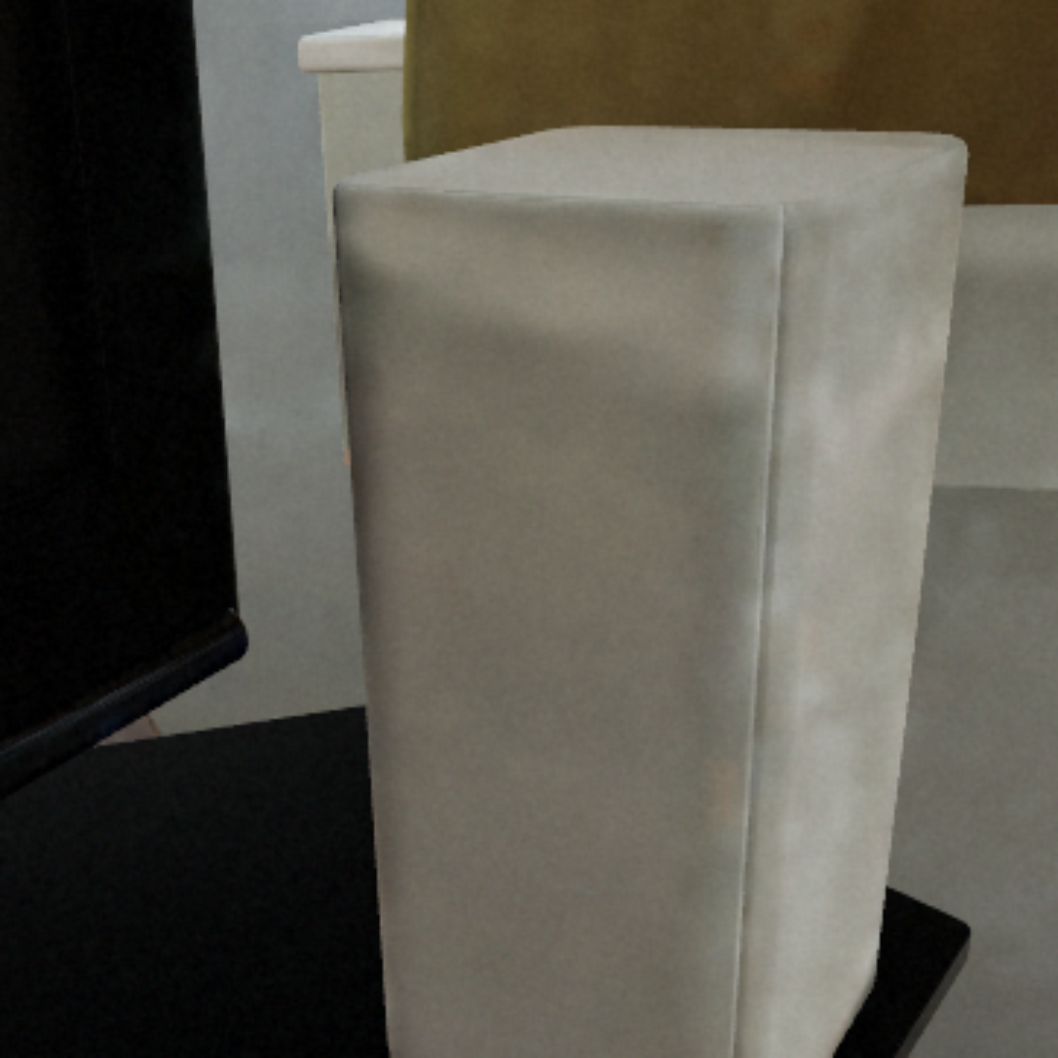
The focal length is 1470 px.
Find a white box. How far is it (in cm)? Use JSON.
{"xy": [574, 486], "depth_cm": 26.2}
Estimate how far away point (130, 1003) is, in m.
0.385
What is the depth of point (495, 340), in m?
0.260
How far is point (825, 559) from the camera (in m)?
0.264
